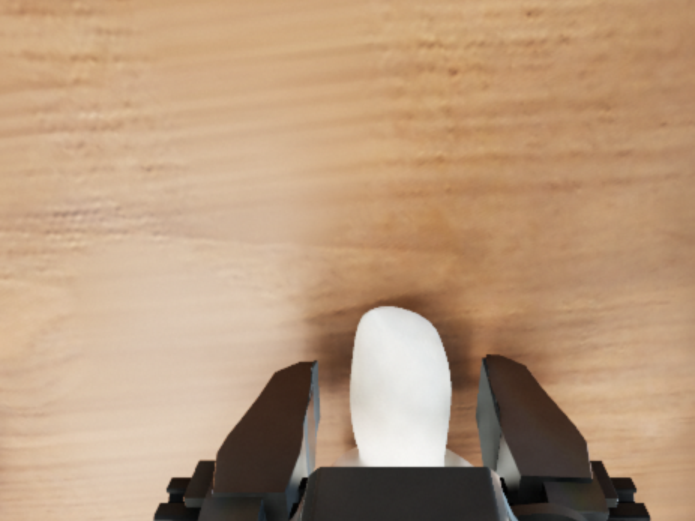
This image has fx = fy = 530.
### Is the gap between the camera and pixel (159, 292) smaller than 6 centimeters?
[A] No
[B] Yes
[A]

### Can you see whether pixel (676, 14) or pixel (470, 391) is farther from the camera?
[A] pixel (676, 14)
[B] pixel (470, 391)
[B]

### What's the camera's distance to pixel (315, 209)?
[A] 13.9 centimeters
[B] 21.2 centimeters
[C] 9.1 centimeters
[A]

